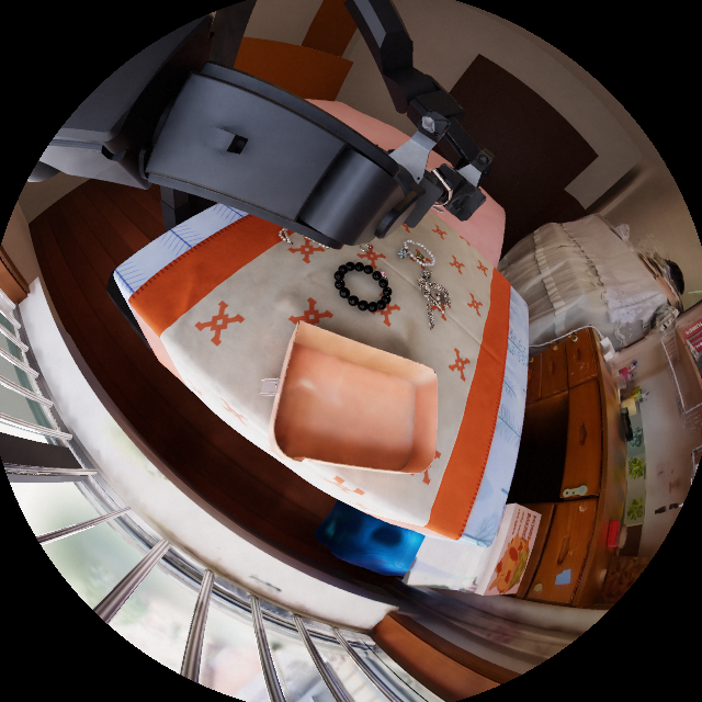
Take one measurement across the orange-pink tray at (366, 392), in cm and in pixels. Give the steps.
True span ≈ 13.9 cm
Opposite edges: (342, 467), (357, 341)
Span in the image = √((357 − 342)² + (467 − 341)²) = 127 px
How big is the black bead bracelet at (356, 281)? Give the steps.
True span ≈ 9.0 cm
Opposite edges: (340, 266), (386, 307)
Span in the image = √((386 − 340)² + (307 − 266)²) = 62 px
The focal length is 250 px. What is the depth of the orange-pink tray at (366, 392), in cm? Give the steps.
Depth = focal length × true span ÷ span in the image = 250 × 13.9 ÷ 127 = 27.4 cm
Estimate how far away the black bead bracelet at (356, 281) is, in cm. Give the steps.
Depth = focal length × true span ÷ span in the image = 250 × 9.0 ÷ 62 = 36.3 cm
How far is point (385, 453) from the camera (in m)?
0.28
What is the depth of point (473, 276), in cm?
54.2
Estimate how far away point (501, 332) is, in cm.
49.6
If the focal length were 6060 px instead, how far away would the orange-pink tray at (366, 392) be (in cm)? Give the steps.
Depth = focal length × true span ÷ span in the image = 6060 × 13.9 ÷ 127 = 663.3 cm
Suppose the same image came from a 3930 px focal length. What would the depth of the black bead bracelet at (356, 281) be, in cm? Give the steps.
Depth = focal length × true span ÷ span in the image = 3930 × 9.0 ÷ 62 = 570.5 cm
